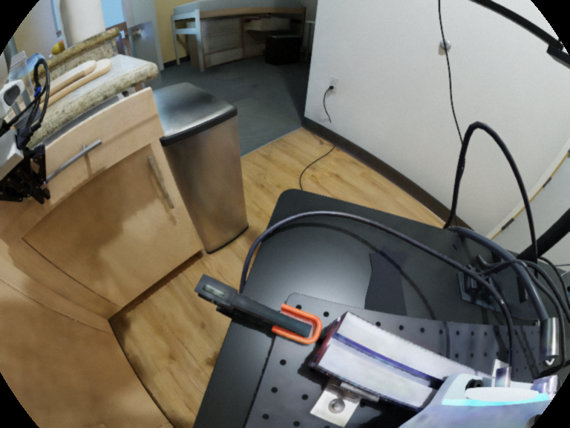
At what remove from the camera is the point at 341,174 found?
141.1 cm

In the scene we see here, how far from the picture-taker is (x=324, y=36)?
109.6 centimetres

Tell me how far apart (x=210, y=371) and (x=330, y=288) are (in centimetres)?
80.4

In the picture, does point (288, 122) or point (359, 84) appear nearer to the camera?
point (359, 84)

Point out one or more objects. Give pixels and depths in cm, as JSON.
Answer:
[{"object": "dark cord", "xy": [352, 217], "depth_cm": 23.2}, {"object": "wooden cutting board", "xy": [99, 71], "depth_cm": 31.6}]

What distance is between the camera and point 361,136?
1.385 m

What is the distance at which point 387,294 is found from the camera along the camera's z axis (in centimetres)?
20.5

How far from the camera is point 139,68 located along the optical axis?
0.320m

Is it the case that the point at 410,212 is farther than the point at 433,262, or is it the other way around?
the point at 410,212

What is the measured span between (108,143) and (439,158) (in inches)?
56.61

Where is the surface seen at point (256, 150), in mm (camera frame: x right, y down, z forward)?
(-198, -441, 1509)

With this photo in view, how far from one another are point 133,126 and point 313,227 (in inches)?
15.81

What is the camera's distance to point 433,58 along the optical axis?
0.749m

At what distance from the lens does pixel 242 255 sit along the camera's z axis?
1024mm

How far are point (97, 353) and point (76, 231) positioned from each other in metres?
0.403

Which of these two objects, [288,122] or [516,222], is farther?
[288,122]

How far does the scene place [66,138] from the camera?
252mm

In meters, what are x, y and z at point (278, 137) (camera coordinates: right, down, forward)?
(-0.047, -0.571, 1.619)
